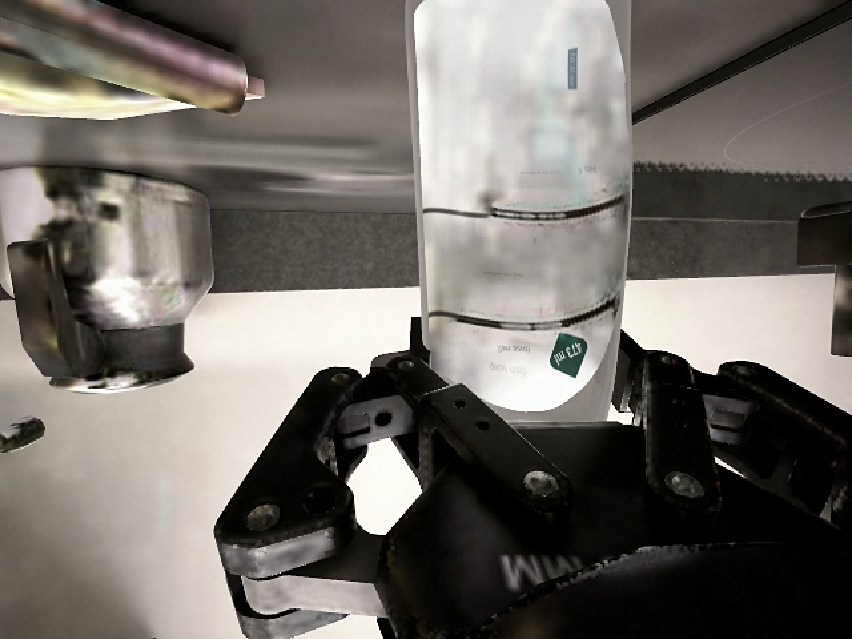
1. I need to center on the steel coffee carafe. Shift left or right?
From what I can see, left.
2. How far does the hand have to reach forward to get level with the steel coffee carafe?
About 0.159 m.
